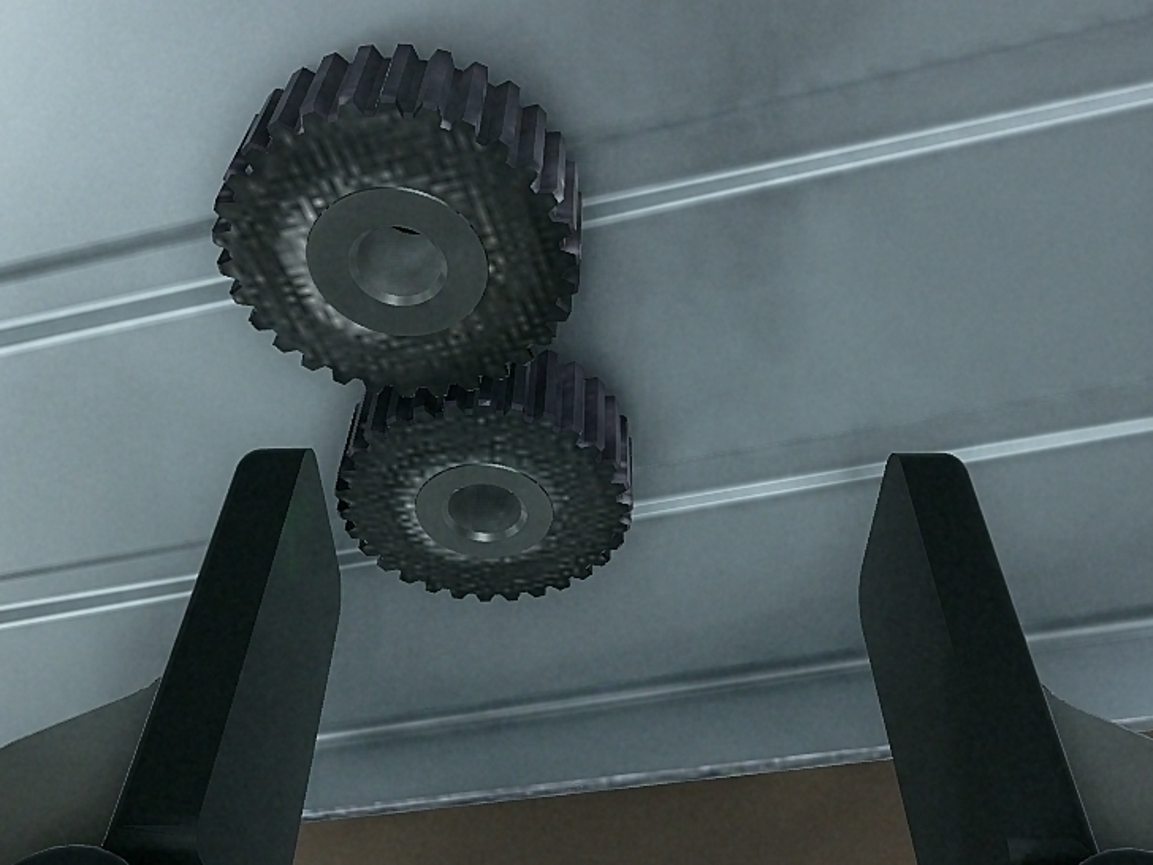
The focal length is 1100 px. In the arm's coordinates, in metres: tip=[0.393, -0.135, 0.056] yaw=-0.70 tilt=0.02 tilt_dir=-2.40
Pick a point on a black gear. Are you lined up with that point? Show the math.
Black gear: at (559, 509)
Going straight down, the gripper lands at: (602, 384)
Error right in the image: about -0.004 m
Error up in the image: about -0.009 m
Image right, in the arm's axes = (cos(yaw), sin(yaw)) = (cos(-0.70), sin(-0.70)) = (0.765, -0.644)
Image up, in the arm's axes = (-sin(yaw), cos(yaw)) = (0.644, 0.765)
Move = error right * image right + error up * image up = -0.004 * (0.765, -0.644) + (-0.009) * (0.644, 0.765) = (-0.009, -0.004) m
New position = tip + move = (0.393, -0.135) + (-0.009, -0.004) = (0.384, -0.139) m
Distance to move = sqrt((-0.009)^2 + (-0.004)^2) = 0.010 m
Lined up (within 0.02 m)? 0.010 < 0.02, so yes
